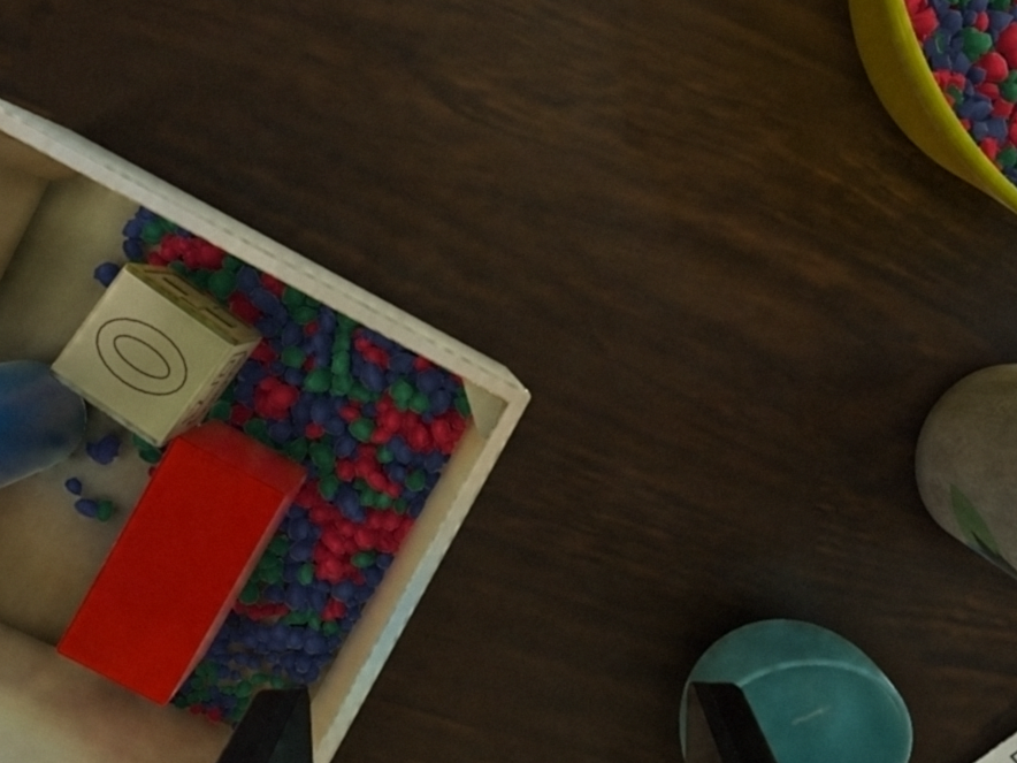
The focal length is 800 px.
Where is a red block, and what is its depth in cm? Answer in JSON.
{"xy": [162, 638], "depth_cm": 18.7}
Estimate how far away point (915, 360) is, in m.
0.239
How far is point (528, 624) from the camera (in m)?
0.238
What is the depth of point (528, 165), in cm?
22.2
